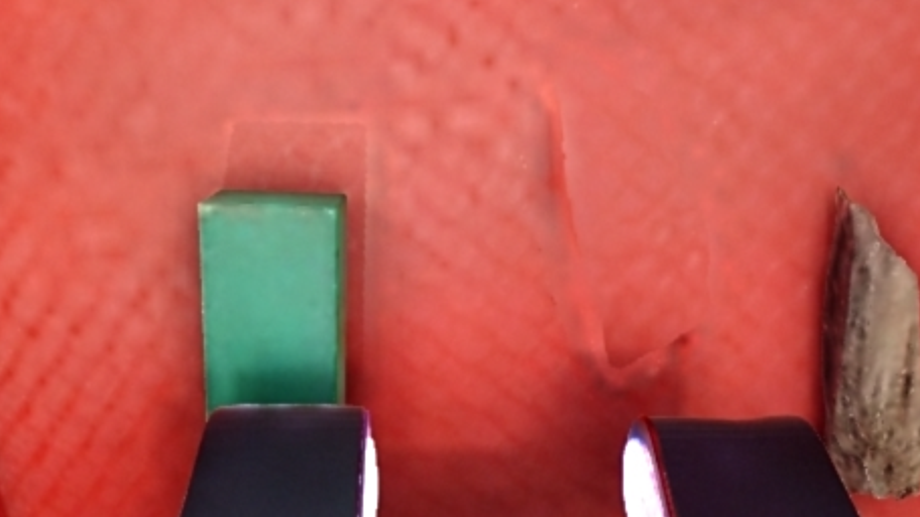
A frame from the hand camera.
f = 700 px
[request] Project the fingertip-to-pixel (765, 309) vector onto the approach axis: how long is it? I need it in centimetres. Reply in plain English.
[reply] 3.5 centimetres from the fingertips.
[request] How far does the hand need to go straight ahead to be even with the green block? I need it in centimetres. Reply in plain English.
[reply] 2.2 centimetres from the fingertips.
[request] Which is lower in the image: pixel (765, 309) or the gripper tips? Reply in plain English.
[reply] The gripper tips are lower in the image.
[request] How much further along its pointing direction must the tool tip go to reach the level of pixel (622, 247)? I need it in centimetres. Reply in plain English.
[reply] About 4.0 centimetres, forward only.
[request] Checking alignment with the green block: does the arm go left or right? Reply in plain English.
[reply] Easy: left.
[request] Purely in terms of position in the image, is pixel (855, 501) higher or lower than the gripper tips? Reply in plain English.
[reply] Pixel (855, 501) is lower in the image.
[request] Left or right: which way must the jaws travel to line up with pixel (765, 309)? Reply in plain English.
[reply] That's right.
